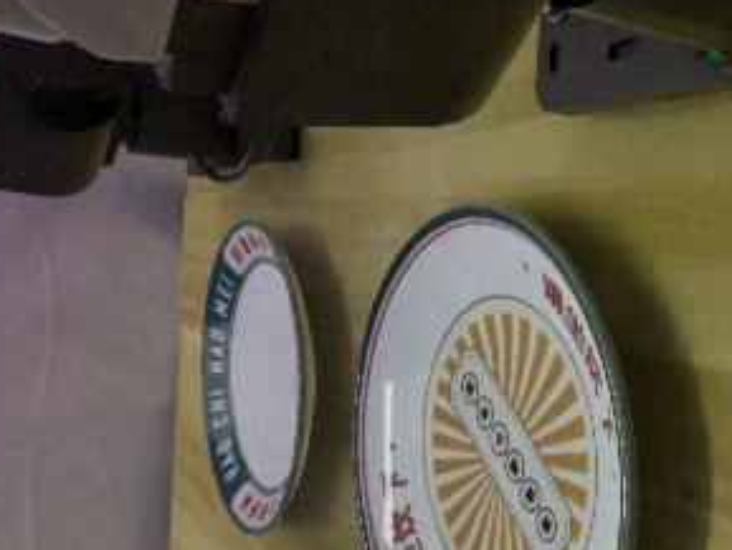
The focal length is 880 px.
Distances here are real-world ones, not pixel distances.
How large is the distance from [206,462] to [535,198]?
466mm

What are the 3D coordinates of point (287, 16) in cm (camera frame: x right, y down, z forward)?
(-1.0, -3.6, 13.1)

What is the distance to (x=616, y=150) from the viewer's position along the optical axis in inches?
11.24

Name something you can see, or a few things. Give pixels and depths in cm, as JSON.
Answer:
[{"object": "green rimmed white plate", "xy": [269, 376], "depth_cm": 56.0}]

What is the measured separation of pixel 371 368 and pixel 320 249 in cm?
13.9

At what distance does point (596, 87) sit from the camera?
26.8 centimetres

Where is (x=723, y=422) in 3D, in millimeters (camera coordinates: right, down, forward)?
(102, 42, 236)

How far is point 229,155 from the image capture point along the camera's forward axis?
23.78 inches

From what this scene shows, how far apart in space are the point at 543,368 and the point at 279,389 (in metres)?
0.267

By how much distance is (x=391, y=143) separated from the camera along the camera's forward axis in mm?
439

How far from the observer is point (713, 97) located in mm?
247

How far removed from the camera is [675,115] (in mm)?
261

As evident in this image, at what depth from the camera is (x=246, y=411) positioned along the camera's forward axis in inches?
23.35

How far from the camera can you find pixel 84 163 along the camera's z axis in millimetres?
570

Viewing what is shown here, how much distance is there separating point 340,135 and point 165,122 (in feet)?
0.450
